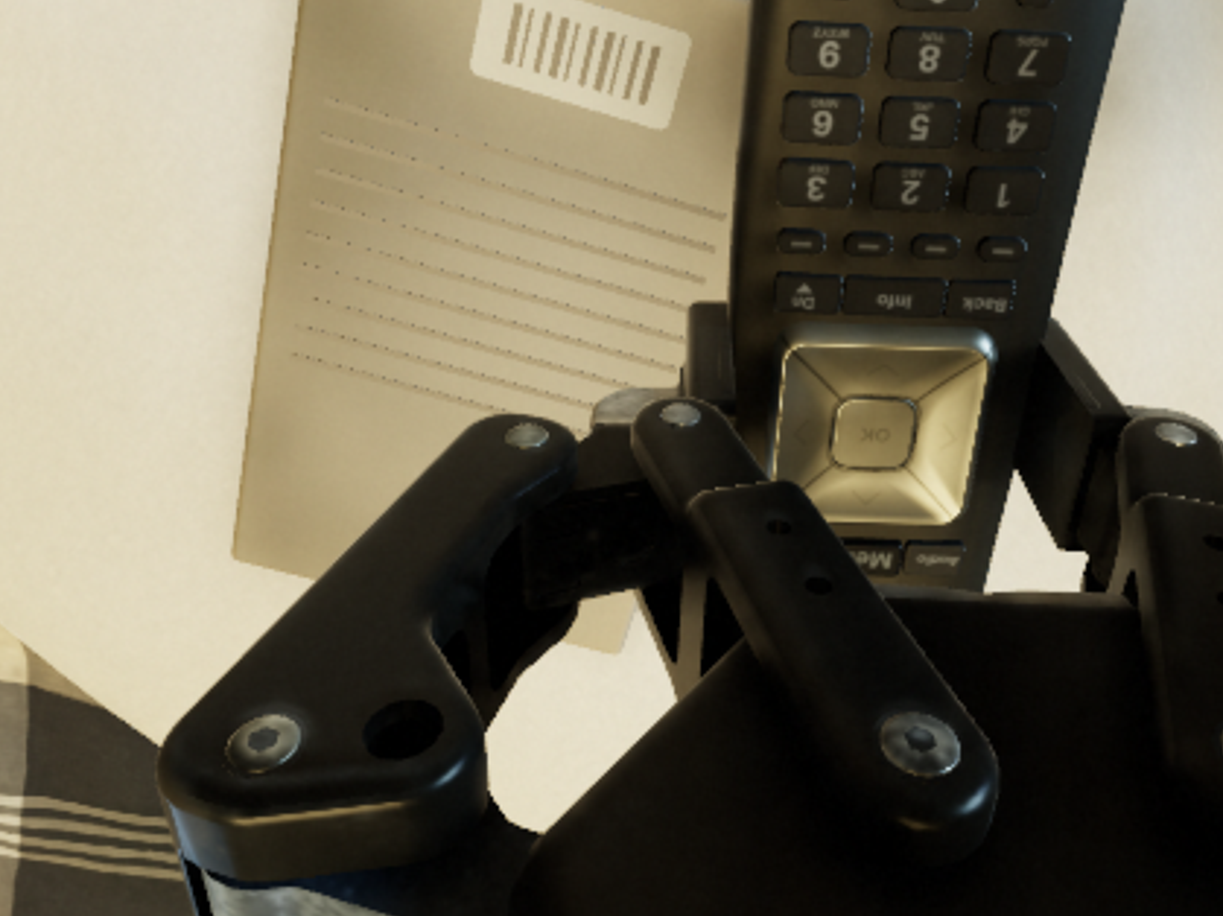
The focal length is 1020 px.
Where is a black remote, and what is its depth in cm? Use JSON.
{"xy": [917, 115], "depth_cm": 13.6}
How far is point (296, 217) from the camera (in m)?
0.23
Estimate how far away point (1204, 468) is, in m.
0.12
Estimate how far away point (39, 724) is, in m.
0.41
